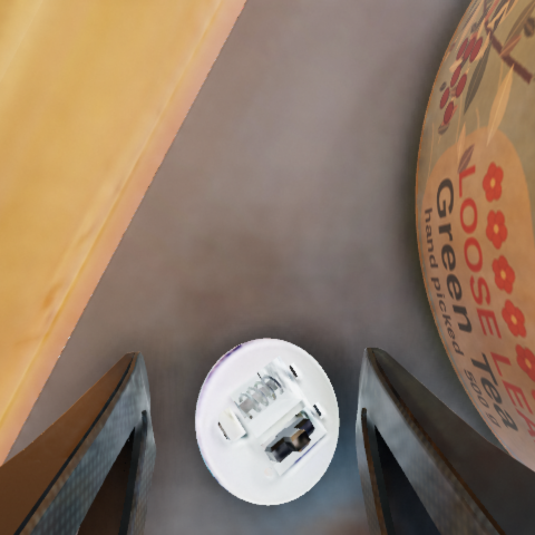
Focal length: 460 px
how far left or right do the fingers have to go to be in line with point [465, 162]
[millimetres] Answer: Right: 40 millimetres.
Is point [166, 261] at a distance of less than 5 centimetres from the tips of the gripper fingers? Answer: Yep.
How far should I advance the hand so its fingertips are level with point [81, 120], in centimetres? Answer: Approx. 1.6 centimetres.
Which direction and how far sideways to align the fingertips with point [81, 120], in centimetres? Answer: Left: 3.1 centimetres.
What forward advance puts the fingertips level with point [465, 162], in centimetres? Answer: Approx. 1.1 centimetres.
